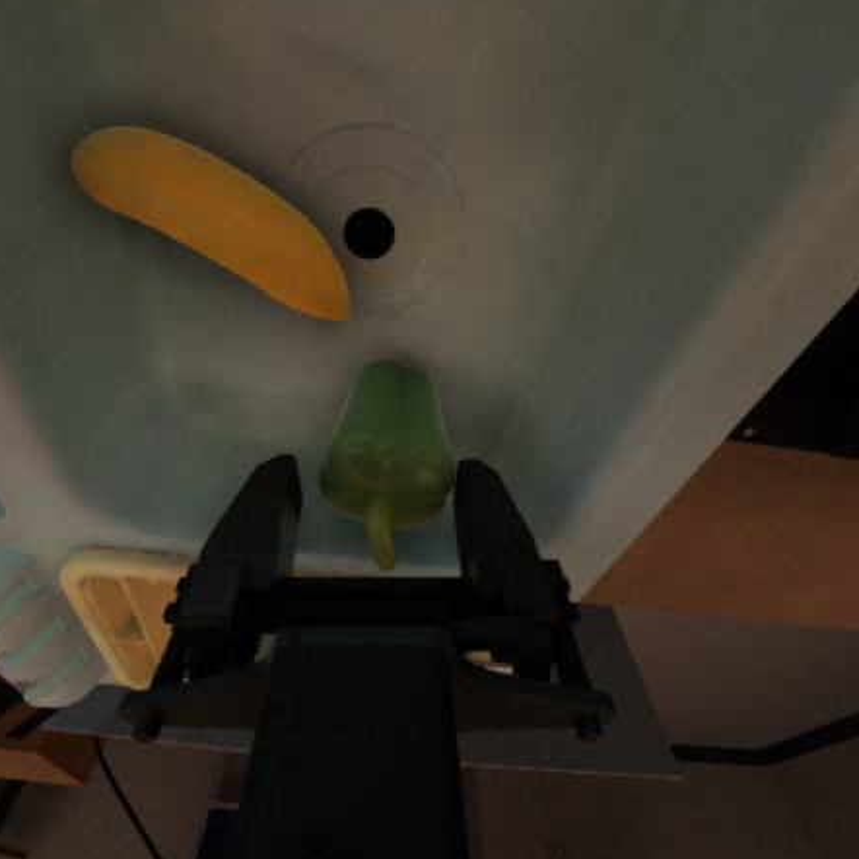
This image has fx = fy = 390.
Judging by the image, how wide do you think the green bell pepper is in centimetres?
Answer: 4.2 centimeters
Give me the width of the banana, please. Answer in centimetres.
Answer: 2.5 centimeters
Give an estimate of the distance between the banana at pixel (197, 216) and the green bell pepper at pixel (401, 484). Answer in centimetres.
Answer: 9.6 centimeters
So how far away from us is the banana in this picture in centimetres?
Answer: 10.5 centimeters
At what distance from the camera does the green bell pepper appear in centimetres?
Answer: 12.0 centimeters
